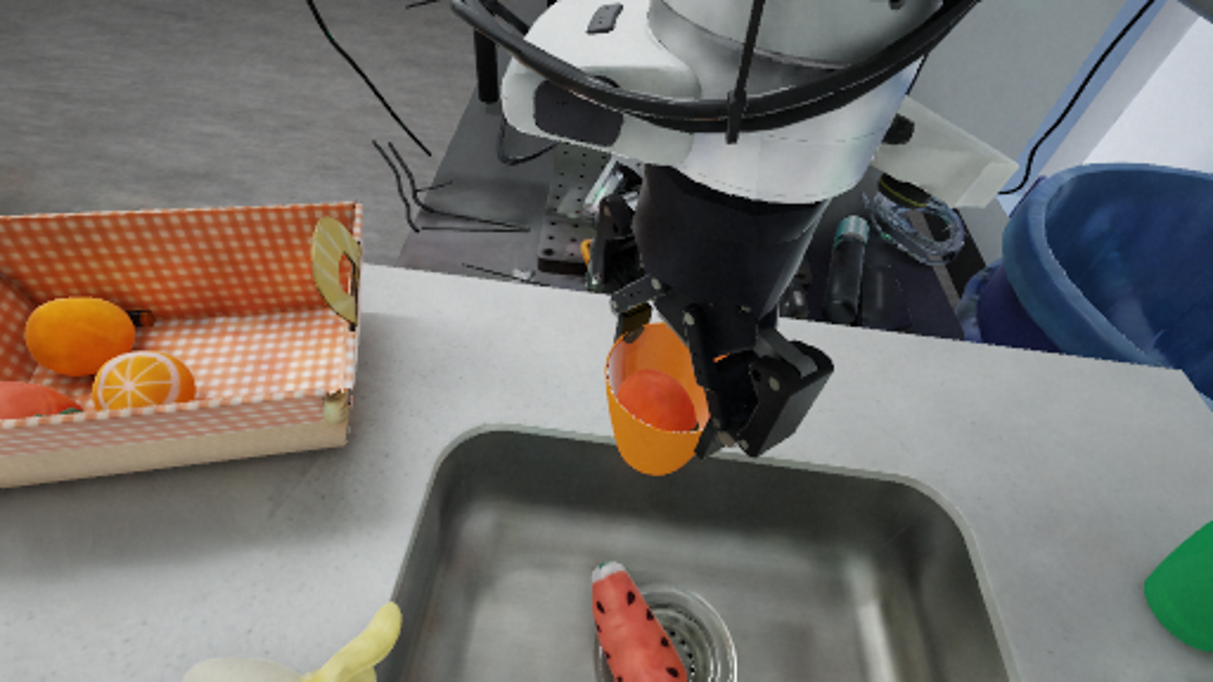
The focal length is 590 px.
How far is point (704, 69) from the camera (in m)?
0.165
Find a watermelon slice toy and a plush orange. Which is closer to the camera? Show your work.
Watermelon slice toy: pixel (638, 635), depth: about 45.2 cm
Plush orange: pixel (79, 332), depth: about 39.8 cm
Depths: 39.8 < 45.2
Closer: plush orange
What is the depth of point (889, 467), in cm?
44.0
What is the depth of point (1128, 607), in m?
0.386
